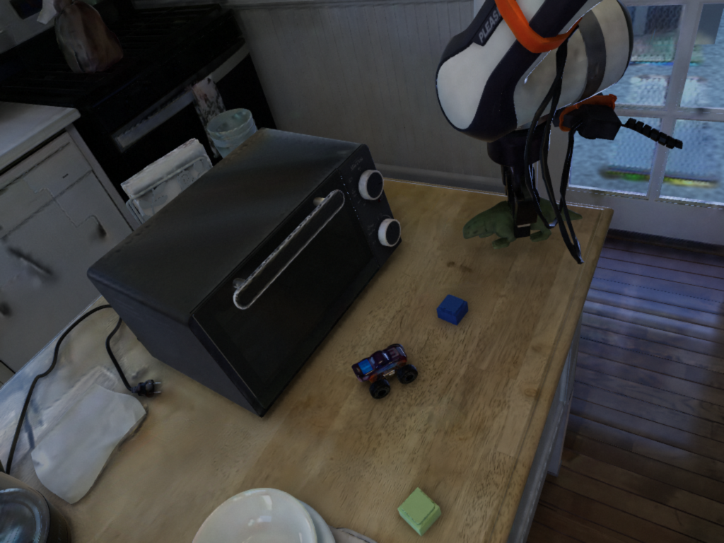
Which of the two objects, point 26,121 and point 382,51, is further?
point 382,51

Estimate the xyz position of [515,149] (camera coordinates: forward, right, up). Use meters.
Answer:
(0.620, 0.183, 0.145)

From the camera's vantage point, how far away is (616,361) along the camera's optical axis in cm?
164.7

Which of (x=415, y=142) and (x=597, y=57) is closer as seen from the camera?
(x=597, y=57)

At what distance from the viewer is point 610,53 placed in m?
0.456

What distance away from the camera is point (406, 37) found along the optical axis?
1890mm

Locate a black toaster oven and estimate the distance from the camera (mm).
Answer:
(300,244), 618 mm

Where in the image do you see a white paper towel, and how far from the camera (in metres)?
[94, 434], 0.710 metres

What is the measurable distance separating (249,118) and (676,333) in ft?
4.885

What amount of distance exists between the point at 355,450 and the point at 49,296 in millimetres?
1547

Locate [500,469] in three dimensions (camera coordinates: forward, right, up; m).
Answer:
(0.578, 0.153, -0.219)

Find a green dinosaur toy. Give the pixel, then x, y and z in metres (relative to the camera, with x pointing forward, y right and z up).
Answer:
(485, 220), at (0.728, 0.172, 0.072)

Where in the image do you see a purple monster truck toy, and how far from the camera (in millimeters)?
(368,368), 660 millimeters

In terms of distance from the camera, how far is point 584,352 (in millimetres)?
1695

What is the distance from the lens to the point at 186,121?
6.556 ft

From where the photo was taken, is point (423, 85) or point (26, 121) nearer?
point (26, 121)

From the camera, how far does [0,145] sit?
61.98 inches

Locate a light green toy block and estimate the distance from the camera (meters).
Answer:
(418, 507), 0.543 meters

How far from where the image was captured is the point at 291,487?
0.614 m

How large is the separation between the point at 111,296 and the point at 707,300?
182.1 centimetres

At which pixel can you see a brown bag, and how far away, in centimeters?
[90, 47], 173.0 centimeters

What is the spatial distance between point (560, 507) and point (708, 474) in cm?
39.1

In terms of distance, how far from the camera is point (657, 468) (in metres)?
1.398
